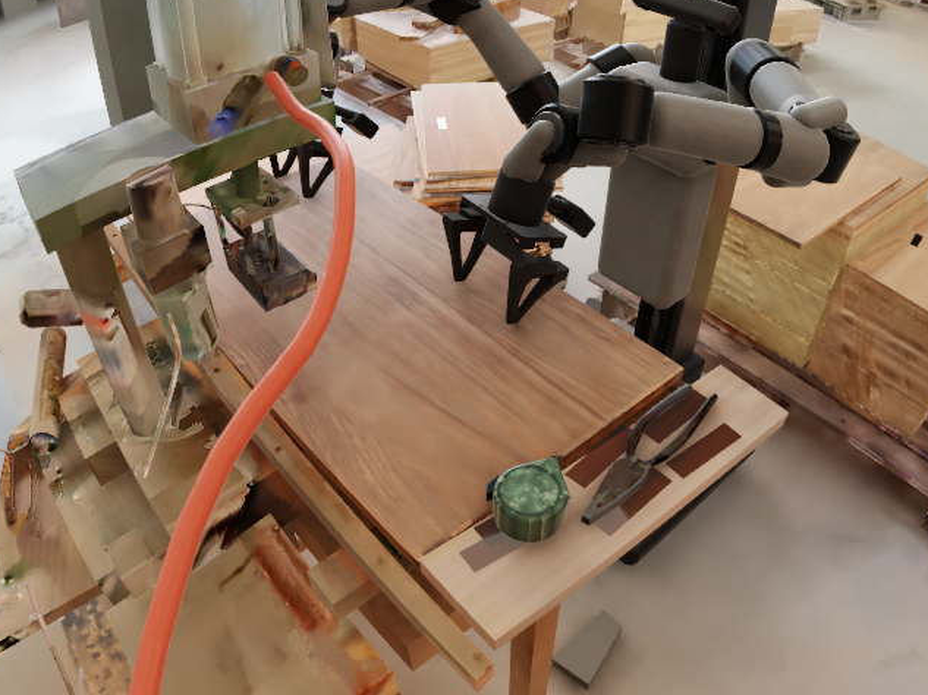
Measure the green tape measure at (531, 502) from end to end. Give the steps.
Physical size ≈ 6.0 cm
Edges: (492, 512), (568, 493)
Size in pixels = √((568 − 492)² + (512 − 493)²) = 78 px
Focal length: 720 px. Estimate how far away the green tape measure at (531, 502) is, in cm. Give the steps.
Distance = focal length × physical size ÷ size in pixels = 720 × 6.0 ÷ 78 = 55.4 cm
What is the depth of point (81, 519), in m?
0.645
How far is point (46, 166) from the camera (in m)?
0.460
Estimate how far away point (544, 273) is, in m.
0.682
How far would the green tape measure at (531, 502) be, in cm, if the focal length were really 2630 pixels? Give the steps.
Distance = focal length × physical size ÷ size in pixels = 2630 × 6.0 ÷ 78 = 202.3 cm
